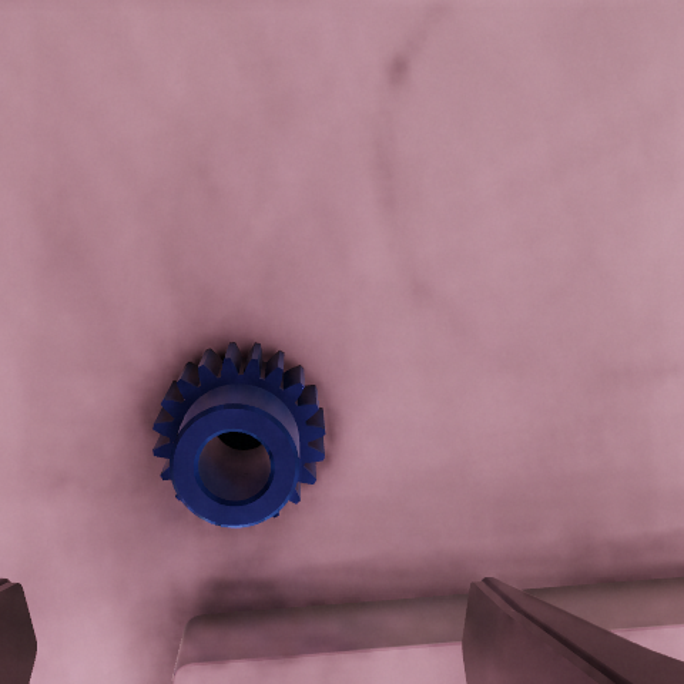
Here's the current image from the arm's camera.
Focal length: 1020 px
The surface at x=508, y=163 — left of the gripper or not? Yes or no?
Answer: no
Which is closer, the surface at x=73, y=180 or the small blue gear at x=197, y=470, to the gripper fingertips?
Answer: the small blue gear at x=197, y=470
lateral delta fingertips to the surface at x=523, y=43
Answer: right: 34 mm
Would the surface at x=523, y=43 remain out ahead of the end effector after it moves 40 mm forward? Yes or no?
Answer: yes
What is the remaining forward travel for the fingers to reach the surface at x=508, y=163?
Answer: 49 mm
